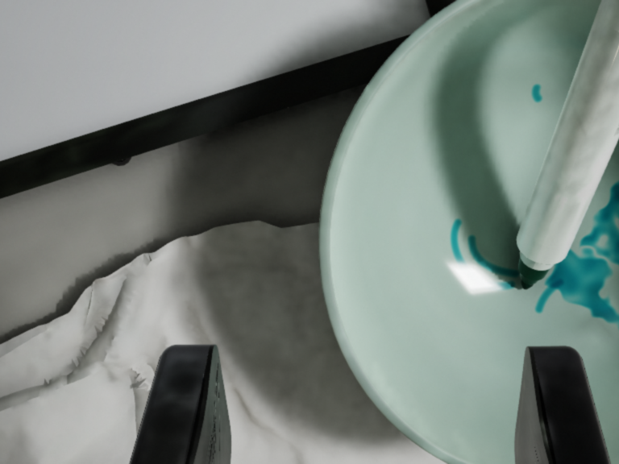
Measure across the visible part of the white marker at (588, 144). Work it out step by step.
Actual span ≈ 1.8 cm
Edge pixels: (554, 131), (611, 153)
Span in pixels = √((611 - 554)² + (153 - 131)²) = 61 px
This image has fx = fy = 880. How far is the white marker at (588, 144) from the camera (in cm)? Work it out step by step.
Distance = focal length · actual span / span in pixels = 880 · 1.8 / 61 = 26.0 cm
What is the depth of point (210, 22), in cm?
27.6
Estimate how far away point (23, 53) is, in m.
0.268
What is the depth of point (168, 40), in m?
0.275
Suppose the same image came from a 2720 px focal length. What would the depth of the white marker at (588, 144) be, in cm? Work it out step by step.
Distance = focal length · actual span / span in pixels = 2720 · 1.8 / 61 = 80.3 cm
